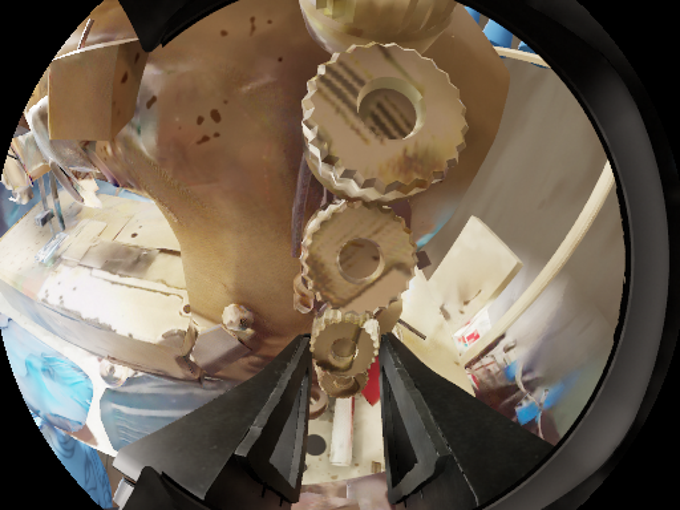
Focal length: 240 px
**Question:** Find the depth of the white cylindrical rod at pixel column 340, row 434.
A) 19.9 centimeters
B) 5.1 centimeters
C) 2.6 centimeters
D) 10.0 centimeters
**Answer:** A

**Question:** Depth reading at the tan sewing machine knob at pixel column 341, row 344?
A) 16.7 centimeters
B) 8.5 centimeters
**Answer:** B

**Question:** How much larger is the depth of the point at column 134, row 331 than that of the point at column 190, row 130?
A) 3.3 centimeters
B) 1.9 centimeters
C) 10.2 centimeters
D) 5.8 centimeters
**Answer:** D

**Question:** Tell me which of the point at column 173, row 327 and the point at column 222, row 380 is more distant from the lens.
A) the point at column 173, row 327
B) the point at column 222, row 380
**Answer:** B

**Question:** How far back from the lens is the point at column 262, row 304?
A) 15.1 centimeters
B) 6.9 centimeters
**Answer:** A

